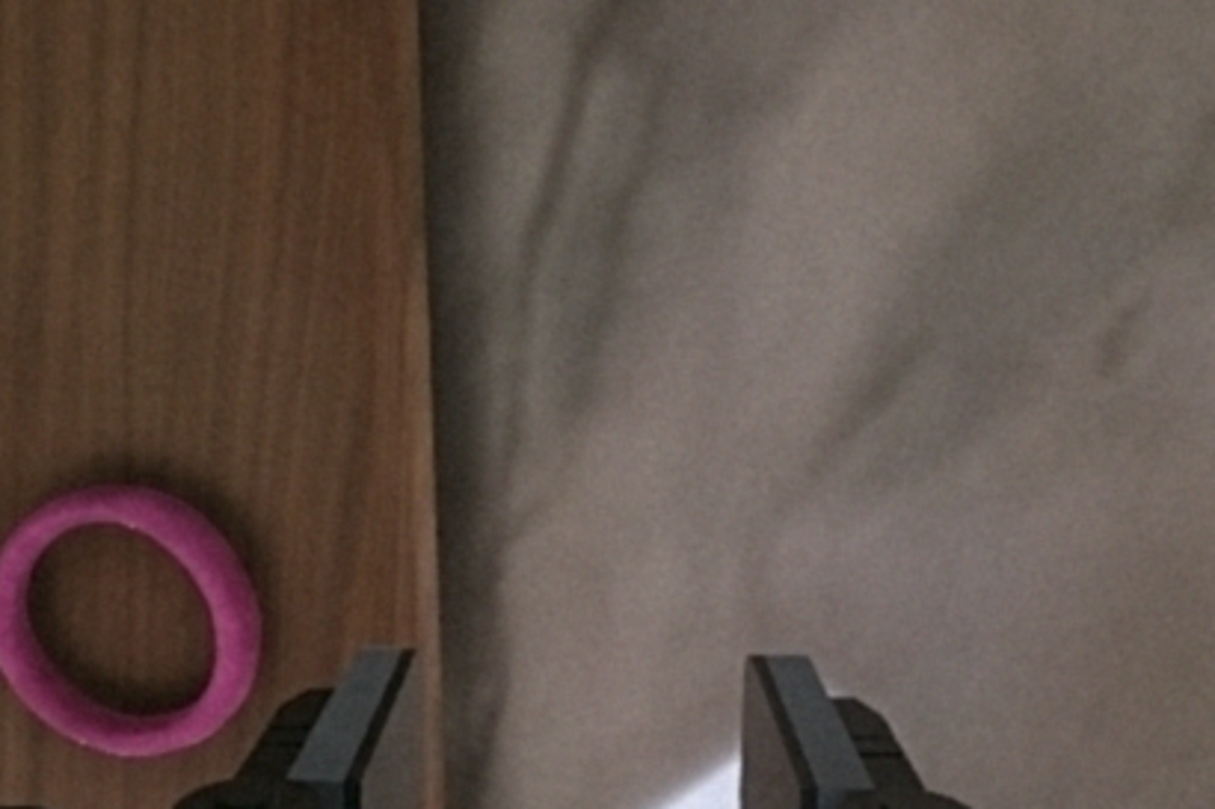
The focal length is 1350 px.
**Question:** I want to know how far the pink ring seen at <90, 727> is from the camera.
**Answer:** 7.8 in

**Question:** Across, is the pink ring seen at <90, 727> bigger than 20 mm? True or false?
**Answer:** true

